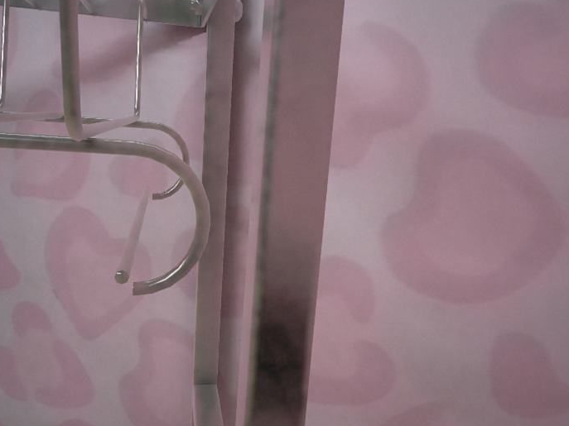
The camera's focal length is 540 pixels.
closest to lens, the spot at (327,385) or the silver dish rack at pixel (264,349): The silver dish rack at pixel (264,349)
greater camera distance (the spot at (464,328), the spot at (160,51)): The spot at (160,51)
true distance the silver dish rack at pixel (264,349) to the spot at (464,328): 16.0 centimetres
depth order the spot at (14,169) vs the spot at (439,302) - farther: The spot at (14,169)
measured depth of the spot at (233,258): 26.7 centimetres
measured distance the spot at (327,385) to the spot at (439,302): 6.9 centimetres
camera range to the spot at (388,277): 23.9 centimetres
